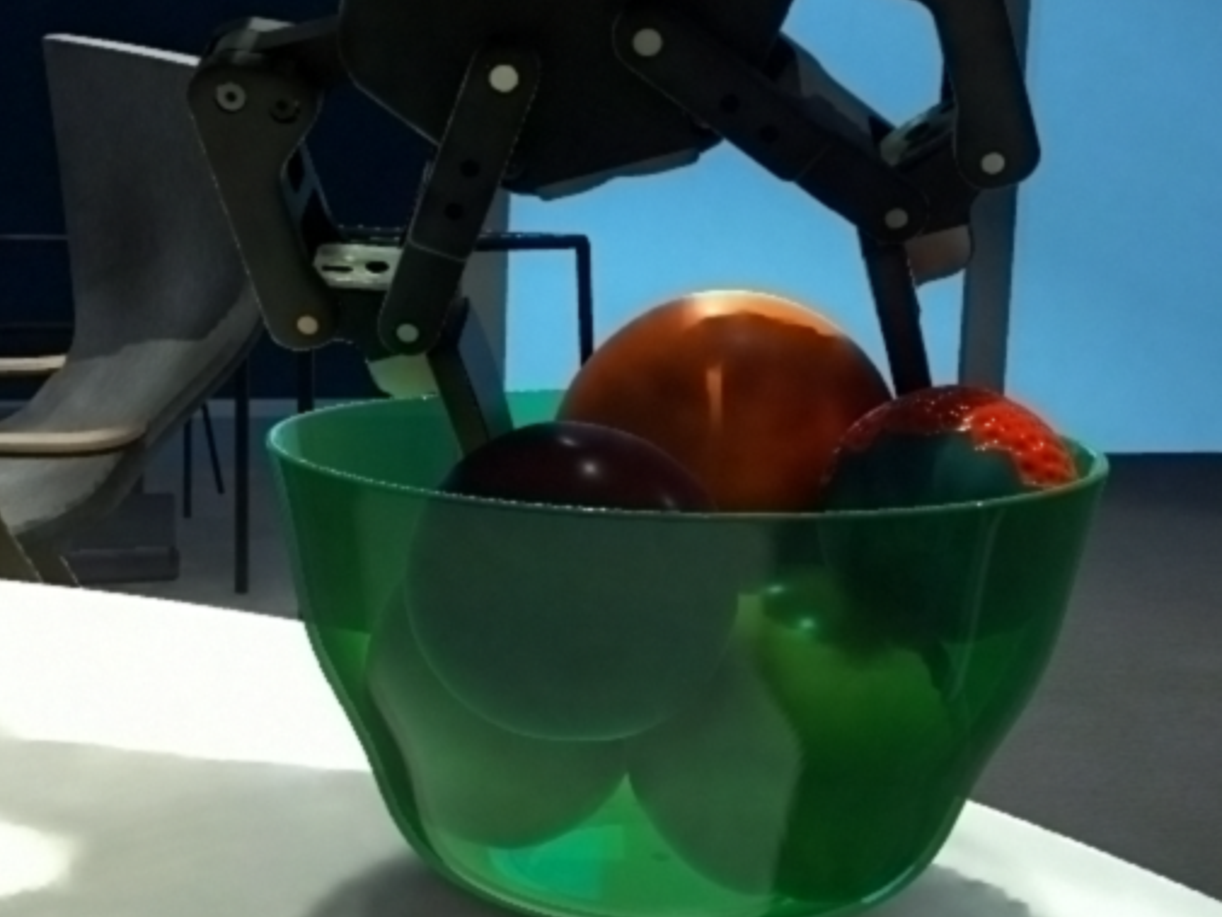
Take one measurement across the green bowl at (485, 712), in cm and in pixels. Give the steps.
Physical size ≈ 12.0 cm
Edges: (314, 652), (1030, 696)
Size in pixels = √((1030 − 314)² + (696 − 652)²) = 717 px
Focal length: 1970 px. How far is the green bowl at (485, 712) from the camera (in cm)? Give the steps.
Depth = focal length × physical size / size in pixels = 1970 × 12.0 / 717 = 33.0 cm
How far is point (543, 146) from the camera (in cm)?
35.4
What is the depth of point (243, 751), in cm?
44.7
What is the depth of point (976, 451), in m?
0.333
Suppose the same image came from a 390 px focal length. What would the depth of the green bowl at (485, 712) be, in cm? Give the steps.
Depth = focal length × physical size / size in pixels = 390 × 12.0 / 717 = 6.5 cm
